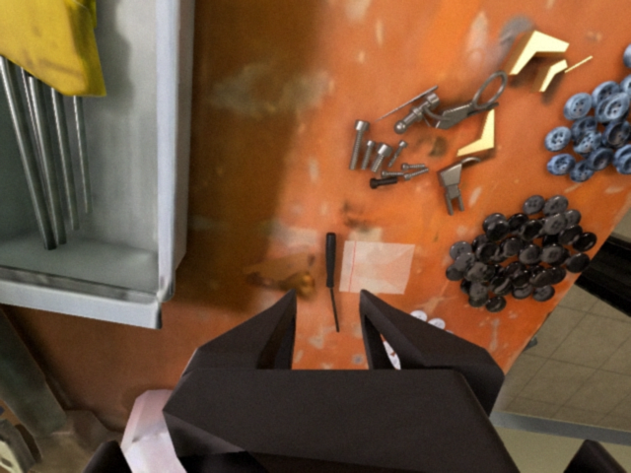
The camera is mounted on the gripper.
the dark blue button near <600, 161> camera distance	15.6 cm
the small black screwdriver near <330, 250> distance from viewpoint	17.6 cm
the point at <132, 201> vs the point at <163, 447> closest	the point at <132, 201>
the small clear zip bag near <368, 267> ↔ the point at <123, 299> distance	15.2 cm
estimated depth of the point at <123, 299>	14.5 cm
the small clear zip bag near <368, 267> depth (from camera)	18.1 cm
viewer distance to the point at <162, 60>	10.0 cm
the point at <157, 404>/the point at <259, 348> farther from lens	the point at <157, 404>
